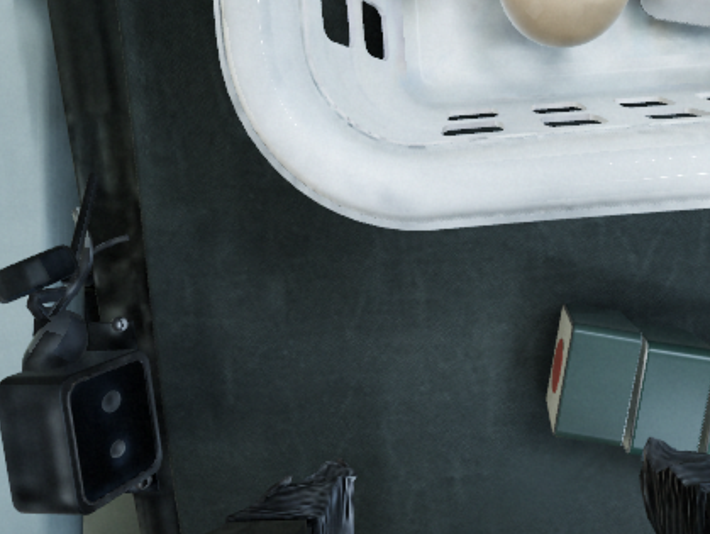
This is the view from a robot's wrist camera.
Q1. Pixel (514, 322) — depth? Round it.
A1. 0.28 metres

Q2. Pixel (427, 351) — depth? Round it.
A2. 0.29 metres

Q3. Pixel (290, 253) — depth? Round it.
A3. 0.29 metres

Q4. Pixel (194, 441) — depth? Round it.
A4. 0.31 metres

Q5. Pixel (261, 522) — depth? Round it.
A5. 0.11 metres

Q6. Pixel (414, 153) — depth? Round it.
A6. 0.17 metres

